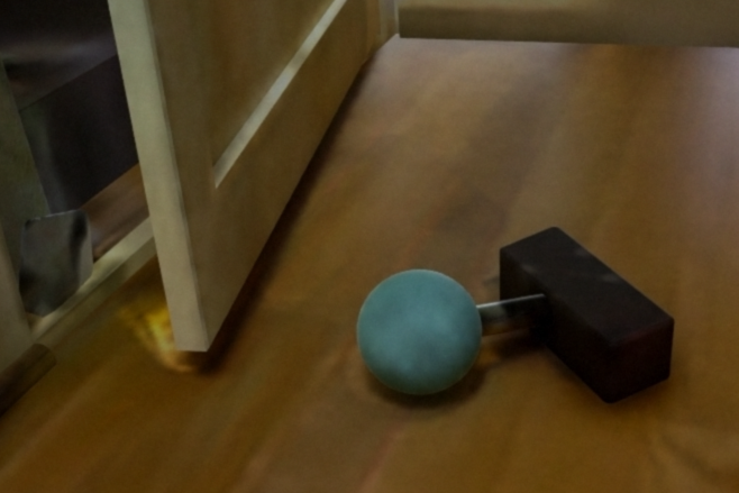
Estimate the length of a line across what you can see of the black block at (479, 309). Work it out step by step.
True size ≈ 14.7 cm
Opposite edges: (362, 305), (673, 318)
Size in pixels = √((673 - 362)² + (318 - 305)²) = 311 px
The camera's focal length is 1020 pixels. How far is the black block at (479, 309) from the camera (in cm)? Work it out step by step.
Distance from the camera = focal length · true size / size in pixels = 1020 · 14.7 / 311 = 48.2 cm
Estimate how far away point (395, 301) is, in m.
0.477
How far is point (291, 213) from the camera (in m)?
0.699
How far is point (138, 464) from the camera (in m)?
0.480
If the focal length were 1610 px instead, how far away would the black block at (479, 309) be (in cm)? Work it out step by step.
Distance from the camera = focal length · true size / size in pixels = 1610 · 14.7 / 311 = 76.1 cm
